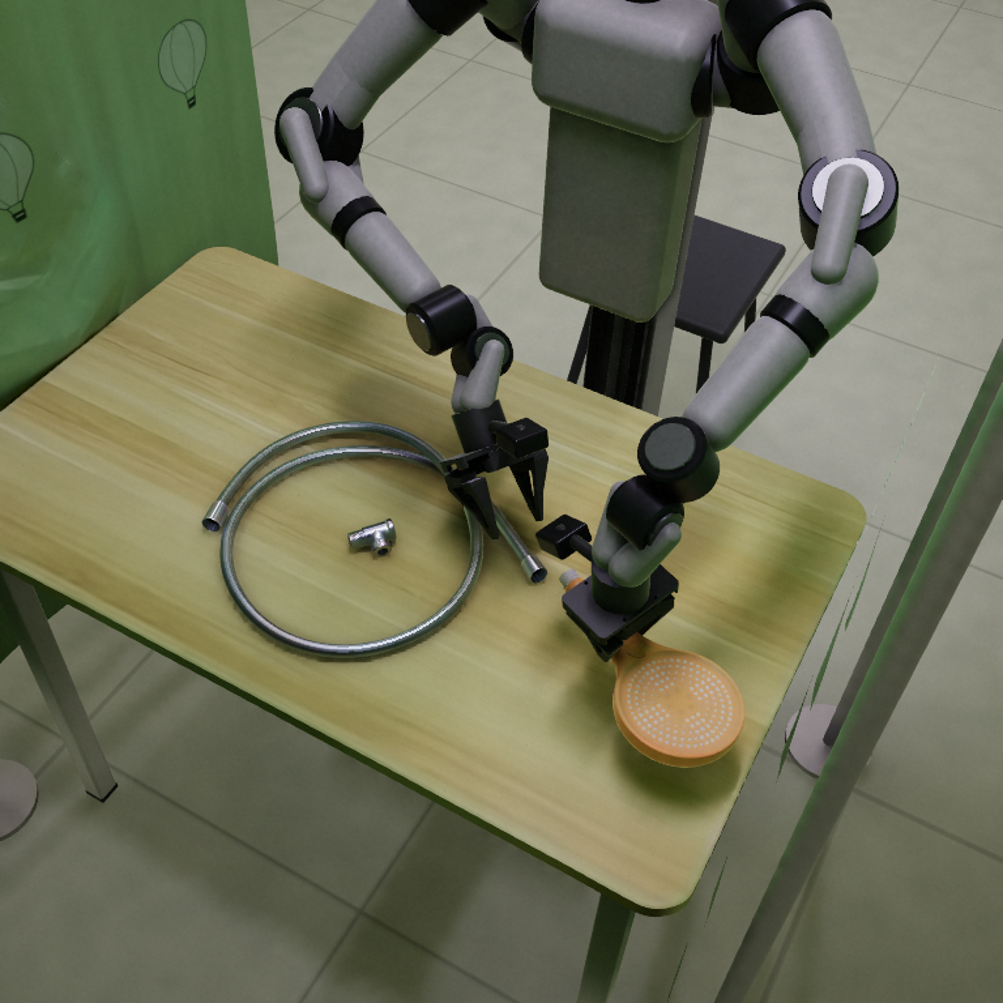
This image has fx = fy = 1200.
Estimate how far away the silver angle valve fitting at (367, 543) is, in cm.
140.9
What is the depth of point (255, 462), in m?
1.477
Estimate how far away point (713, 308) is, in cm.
218.8
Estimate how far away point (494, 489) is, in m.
1.479
